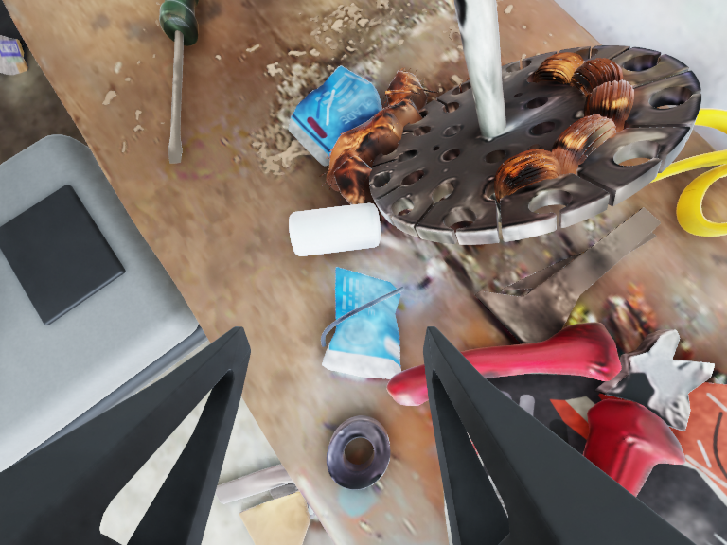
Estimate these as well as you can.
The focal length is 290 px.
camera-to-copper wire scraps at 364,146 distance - 180 millimetres
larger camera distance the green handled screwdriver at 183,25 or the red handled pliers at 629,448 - The green handled screwdriver
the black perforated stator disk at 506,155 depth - 131 millimetres
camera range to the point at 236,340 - 99 millimetres
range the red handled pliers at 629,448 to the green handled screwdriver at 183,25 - 368 millimetres
